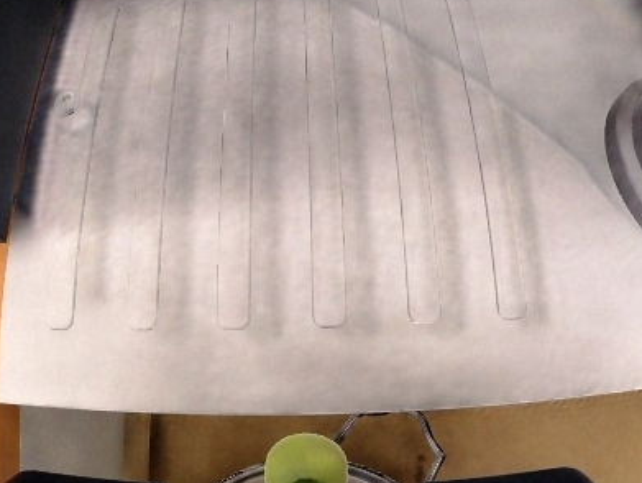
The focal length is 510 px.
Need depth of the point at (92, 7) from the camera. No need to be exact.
12 cm
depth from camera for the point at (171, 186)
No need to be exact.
10 cm
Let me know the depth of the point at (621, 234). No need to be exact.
10 cm
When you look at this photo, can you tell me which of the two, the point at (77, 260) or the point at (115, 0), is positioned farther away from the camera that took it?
the point at (115, 0)
